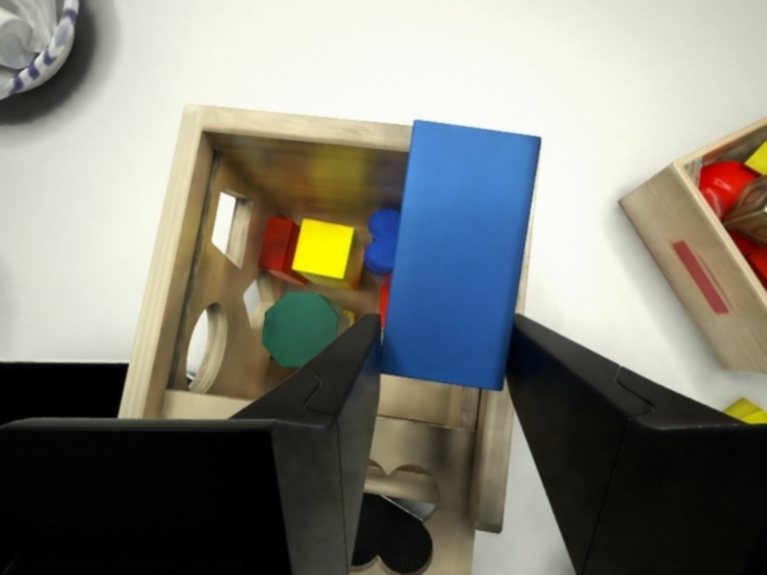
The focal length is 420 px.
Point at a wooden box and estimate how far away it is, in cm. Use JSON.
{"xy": [682, 248], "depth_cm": 25.5}
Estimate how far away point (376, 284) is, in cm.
28.3
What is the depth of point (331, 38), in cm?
32.4
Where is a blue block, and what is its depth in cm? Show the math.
Location: (431, 286)
Edges: (441, 383), (477, 127)
Size in the image = sqrt((477 - 441)^2 + (383 - 127)^2) = 259 px
Physical size: about 6.0 cm
Depth = focal length * physical size / size in the image = 420 * 6.0 / 259 = 9.7 cm
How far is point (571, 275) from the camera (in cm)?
28.9
